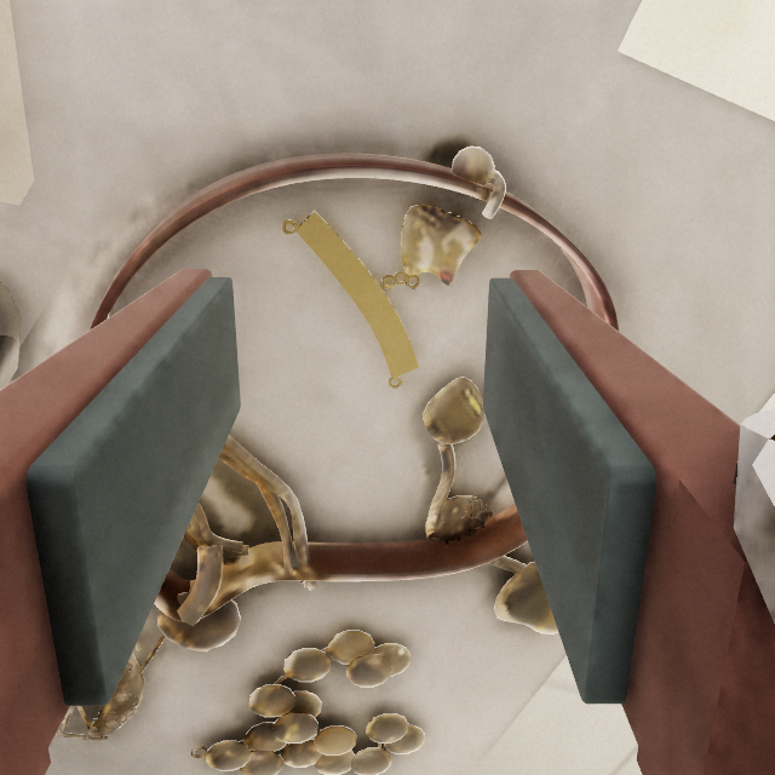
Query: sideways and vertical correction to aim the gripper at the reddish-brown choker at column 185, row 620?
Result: Left: 43 millimetres / down: 82 millimetres
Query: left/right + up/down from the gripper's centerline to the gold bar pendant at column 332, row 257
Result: Left: 7 millimetres / up: 2 millimetres
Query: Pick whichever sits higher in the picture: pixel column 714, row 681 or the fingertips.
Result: The fingertips
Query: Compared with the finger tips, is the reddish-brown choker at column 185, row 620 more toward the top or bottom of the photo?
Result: Bottom
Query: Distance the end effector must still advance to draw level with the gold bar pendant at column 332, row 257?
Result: About 53 millimetres
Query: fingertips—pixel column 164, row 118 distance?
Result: About 66 millimetres
